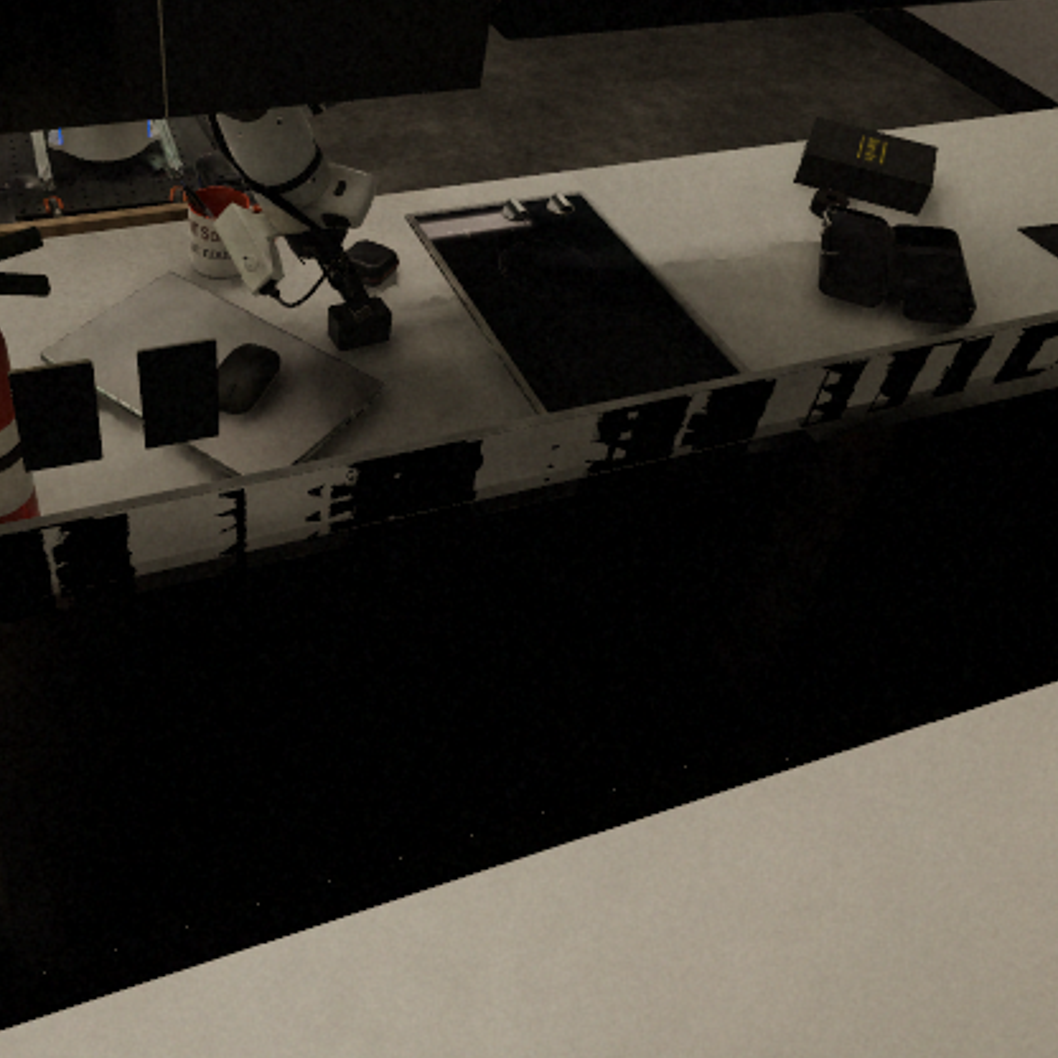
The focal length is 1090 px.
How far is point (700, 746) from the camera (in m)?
2.02
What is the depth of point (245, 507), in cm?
113.0
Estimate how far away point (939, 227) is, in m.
1.67
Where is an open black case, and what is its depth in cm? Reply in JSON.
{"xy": [939, 275], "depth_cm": 161.7}
